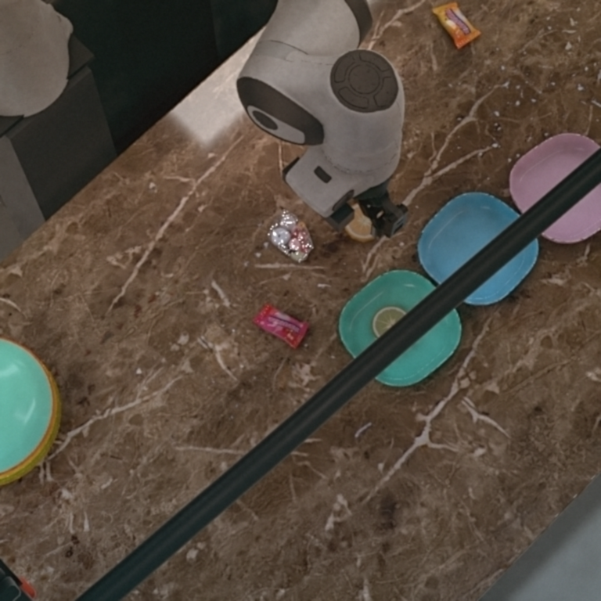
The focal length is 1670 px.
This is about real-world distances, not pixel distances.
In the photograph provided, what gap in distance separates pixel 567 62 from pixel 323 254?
409mm

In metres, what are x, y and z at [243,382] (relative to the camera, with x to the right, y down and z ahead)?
(-0.068, 0.099, 2.011)

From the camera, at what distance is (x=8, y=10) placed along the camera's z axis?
1922mm

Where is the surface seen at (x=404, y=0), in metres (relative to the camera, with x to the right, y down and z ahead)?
(0.135, -0.392, 2.177)

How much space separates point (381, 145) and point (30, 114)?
1.921ft

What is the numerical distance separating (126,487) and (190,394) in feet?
0.445

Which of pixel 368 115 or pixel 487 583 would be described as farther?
pixel 487 583

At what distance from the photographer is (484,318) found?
79.96 inches

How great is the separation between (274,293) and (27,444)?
1.179 feet

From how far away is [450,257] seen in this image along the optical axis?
6.742 ft

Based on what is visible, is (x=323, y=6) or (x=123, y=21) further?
(x=123, y=21)

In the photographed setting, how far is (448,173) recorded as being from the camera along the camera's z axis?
2095 millimetres

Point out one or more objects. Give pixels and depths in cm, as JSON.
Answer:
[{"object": "pink wrapped candy", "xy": [274, 322], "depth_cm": 202.0}, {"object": "orange wrapped candy", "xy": [451, 24], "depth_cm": 214.8}]

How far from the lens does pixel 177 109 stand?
213.2 cm

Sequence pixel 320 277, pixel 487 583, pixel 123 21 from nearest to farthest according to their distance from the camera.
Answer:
pixel 487 583
pixel 320 277
pixel 123 21

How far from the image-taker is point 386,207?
1.898 m

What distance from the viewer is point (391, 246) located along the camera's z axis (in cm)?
206.5

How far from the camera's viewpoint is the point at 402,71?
2143 millimetres
